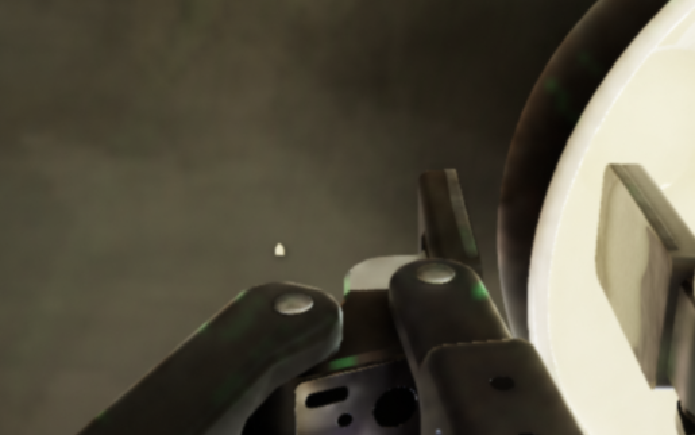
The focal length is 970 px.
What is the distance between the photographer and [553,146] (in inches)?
5.73

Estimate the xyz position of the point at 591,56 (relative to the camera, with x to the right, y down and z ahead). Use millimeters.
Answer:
(37, -24, 146)

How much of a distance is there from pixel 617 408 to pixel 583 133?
7.4cm

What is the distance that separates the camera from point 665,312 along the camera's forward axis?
0.439 feet

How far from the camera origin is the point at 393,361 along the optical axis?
0.12m

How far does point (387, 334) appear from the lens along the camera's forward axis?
122 millimetres

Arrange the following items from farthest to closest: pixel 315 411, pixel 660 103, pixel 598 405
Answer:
pixel 660 103 > pixel 598 405 > pixel 315 411

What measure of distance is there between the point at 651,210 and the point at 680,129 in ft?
0.27

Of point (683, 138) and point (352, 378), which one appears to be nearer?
point (352, 378)

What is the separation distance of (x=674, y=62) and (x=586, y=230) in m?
0.04

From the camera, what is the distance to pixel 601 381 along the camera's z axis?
194 mm

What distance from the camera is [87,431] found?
97 mm

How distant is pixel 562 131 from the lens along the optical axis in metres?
0.14

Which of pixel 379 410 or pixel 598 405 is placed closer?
pixel 379 410

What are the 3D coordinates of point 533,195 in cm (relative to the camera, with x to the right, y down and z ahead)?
(2.9, -0.3, 14.9)

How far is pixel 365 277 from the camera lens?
135 millimetres

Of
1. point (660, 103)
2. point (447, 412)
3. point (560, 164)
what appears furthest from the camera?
point (660, 103)

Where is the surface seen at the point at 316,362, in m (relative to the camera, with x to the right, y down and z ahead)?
(-0.004, 0.017, 0.114)

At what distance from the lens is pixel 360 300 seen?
13.0 cm

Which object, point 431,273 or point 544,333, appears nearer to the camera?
point 431,273

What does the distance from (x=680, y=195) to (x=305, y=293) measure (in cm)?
13.2

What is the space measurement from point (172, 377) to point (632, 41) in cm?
8.1

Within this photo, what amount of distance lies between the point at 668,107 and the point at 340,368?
130 millimetres
